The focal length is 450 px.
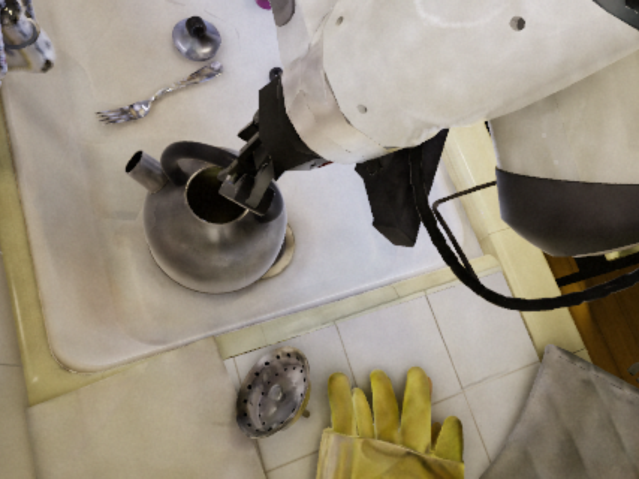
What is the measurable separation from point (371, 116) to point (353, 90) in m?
0.01

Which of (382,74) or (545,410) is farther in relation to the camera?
(545,410)

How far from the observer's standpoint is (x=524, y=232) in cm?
25.6

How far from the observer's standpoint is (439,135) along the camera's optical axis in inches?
13.19

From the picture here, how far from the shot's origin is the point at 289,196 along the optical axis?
0.71 meters

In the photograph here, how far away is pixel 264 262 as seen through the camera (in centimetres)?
59.0

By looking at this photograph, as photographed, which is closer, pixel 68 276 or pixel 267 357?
pixel 267 357

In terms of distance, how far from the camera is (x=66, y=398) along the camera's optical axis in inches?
15.87

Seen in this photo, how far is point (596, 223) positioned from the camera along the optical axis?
0.22 metres

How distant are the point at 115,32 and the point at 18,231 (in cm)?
41.7

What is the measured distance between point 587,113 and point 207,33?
2.151 feet

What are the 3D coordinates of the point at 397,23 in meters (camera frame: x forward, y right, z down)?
(0.181, 0.031, -0.087)

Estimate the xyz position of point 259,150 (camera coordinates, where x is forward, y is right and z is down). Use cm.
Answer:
(35.4, -4.7, -6.9)

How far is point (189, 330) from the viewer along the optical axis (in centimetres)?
61.2

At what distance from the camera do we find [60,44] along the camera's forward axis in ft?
2.22

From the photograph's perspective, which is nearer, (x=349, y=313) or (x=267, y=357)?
(x=267, y=357)

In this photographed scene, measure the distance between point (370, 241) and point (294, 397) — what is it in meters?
0.35
